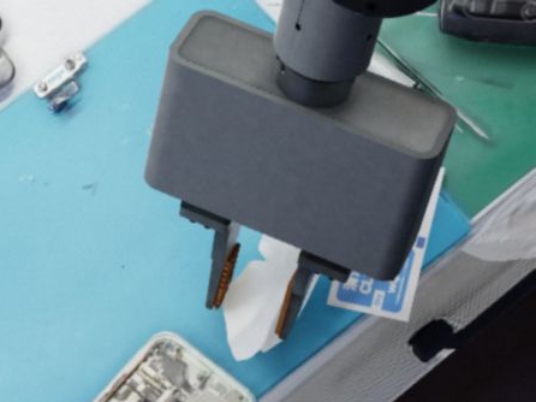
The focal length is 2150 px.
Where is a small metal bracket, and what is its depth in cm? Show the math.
Position in the image: (46, 89)
Endpoints: (36, 95), (84, 57)
Apparent size = √((84 − 36)² + (95 − 57)²) = 61 px
True size ≈ 3.6 cm
Depth = focal length × true size / apparent size = 2150 × 3.6 / 61 = 126.9 cm
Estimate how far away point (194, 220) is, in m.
1.080
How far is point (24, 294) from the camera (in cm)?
118.1
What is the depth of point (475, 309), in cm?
131.1
